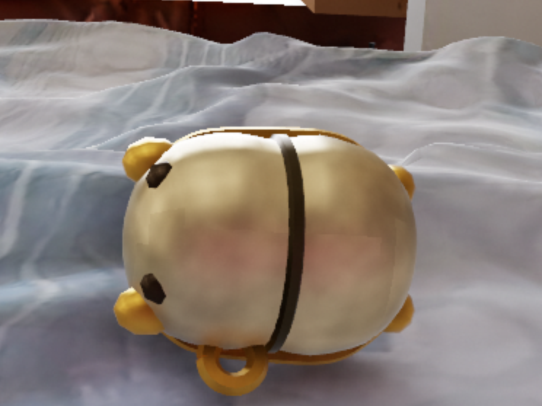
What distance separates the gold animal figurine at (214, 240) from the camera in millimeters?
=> ~114 mm
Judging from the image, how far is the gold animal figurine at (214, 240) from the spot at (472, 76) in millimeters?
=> ~268 mm
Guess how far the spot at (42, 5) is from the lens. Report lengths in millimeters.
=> ~637 mm
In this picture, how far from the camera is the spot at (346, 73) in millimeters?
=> ~365 mm
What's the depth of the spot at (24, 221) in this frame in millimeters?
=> ~163 mm
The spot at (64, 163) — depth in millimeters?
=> ~177 mm
